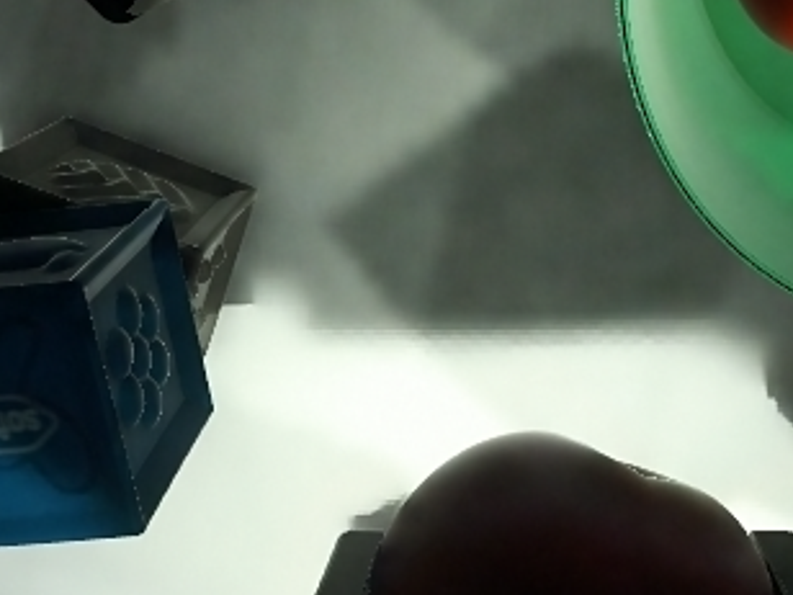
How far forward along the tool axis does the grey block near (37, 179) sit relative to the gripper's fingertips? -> 11.5 centimeters
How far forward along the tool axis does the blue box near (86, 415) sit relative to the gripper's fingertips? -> 5.4 centimeters
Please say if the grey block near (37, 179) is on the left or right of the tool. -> left
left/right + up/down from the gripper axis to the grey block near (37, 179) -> left: 12.2 centimeters, then up: 4.7 centimeters
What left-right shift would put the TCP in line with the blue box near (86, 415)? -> left: 9.0 centimeters
